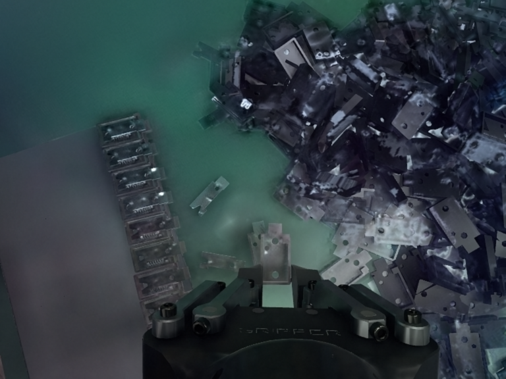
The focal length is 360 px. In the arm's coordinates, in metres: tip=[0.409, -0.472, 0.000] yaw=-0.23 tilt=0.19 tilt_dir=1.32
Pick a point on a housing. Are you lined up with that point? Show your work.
Housing: pixel (141, 202)
Where the gripper would land: (273, 264)
Offset right in the picture: about -0.097 m
Offset up in the picture: about 0.042 m
Picture right, in the arm's axes = (cos(yaw), sin(yaw)) = (cos(-0.23), sin(-0.23)) = (0.974, -0.228)
Picture up, in the arm's axes = (-sin(yaw), cos(yaw)) = (0.228, 0.974)
Move = offset right * picture right + offset up * picture up = -0.097 * (0.974, -0.228) + 0.042 * (0.228, 0.974) = (-0.085, 0.063) m
Goal = tip + move = (0.409, -0.472) + (-0.085, 0.063) = (0.324, -0.409) m
Distance to move = sqrt((-0.085)^2 + 0.063^2) = 0.106 m
Lined up (within 0.02 m)? 0.106 >= 0.02, so no
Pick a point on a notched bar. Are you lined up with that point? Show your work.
Notched bar: pixel (205, 193)
Where the gripper would land: (273, 264)
Offset right in the picture: about -0.051 m
Offset up in the picture: about 0.051 m
Picture right, in the arm's axes = (cos(yaw), sin(yaw)) = (cos(-0.23), sin(-0.23)) = (0.974, -0.228)
Picture up, in the arm's axes = (-sin(yaw), cos(yaw)) = (0.228, 0.974)
Move = offset right * picture right + offset up * picture up = -0.051 * (0.974, -0.228) + 0.051 * (0.228, 0.974) = (-0.038, 0.061) m
Goal = tip + move = (0.409, -0.472) + (-0.038, 0.061) = (0.371, -0.411) m
Distance to move = sqrt((-0.038)^2 + 0.061^2) = 0.072 m
Lined up (within 0.02 m)? 0.072 >= 0.02, so no
